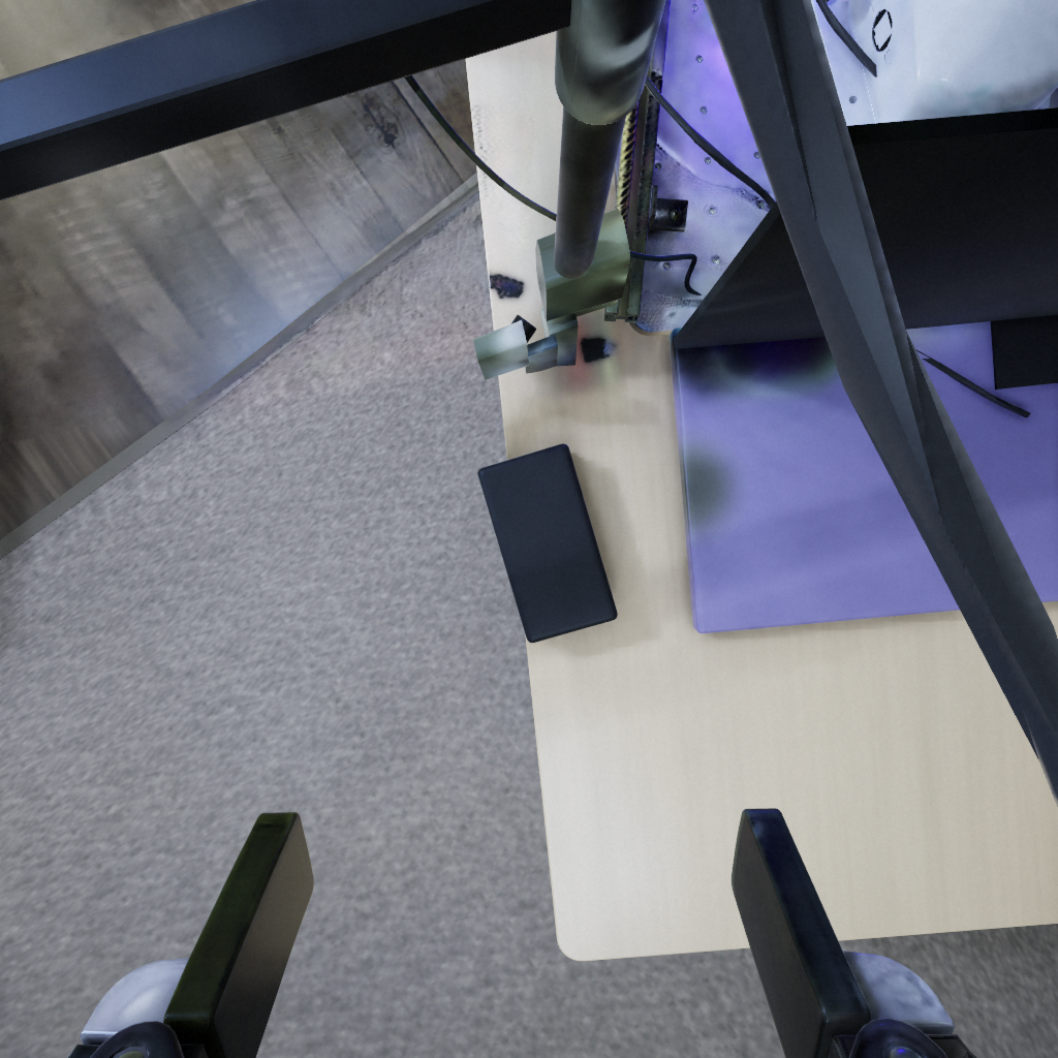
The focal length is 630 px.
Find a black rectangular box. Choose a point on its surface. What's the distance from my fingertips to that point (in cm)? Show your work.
Where the fingertips would meet: pixel (521, 794), depth: about 13.7 cm
Black rectangular box: pixel (531, 509), depth: about 48.8 cm
Forward = object depth - fingertip depth = 48.8 - 13.7 = 35.1 cm
Right of the fingertips: about 0.4 cm
Down from the fingertips: about -7.3 cm
Total distance = sqrt(forward^2 + right^2 + down^2) = sqrt(35.1^2 + 0.4^2 + (-7.3)^2) = 35.9 cm
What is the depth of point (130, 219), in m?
1.26
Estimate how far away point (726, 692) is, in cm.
53.9
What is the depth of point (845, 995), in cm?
8.9
